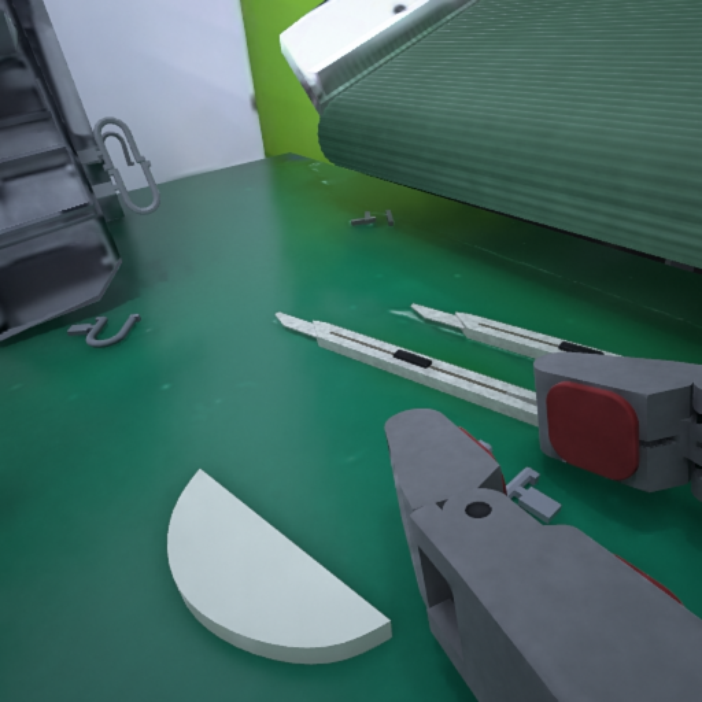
From the lens, the utility knife at (399,362) is about 26.1 cm away.
The grey hook at (549,512) has a depth from the camera of 18.3 cm.
Between the spot at (418,531) and the spot at (678,369), the one more in the foreground is the spot at (418,531).
Looking through the camera, the spot at (584,465) is about 17.8 cm away.
Of the two, the spot at (547,198) and the spot at (595,592), the one nearest the camera is the spot at (595,592).
From where the picture was taken, the spot at (347,119) is about 41.6 cm away.
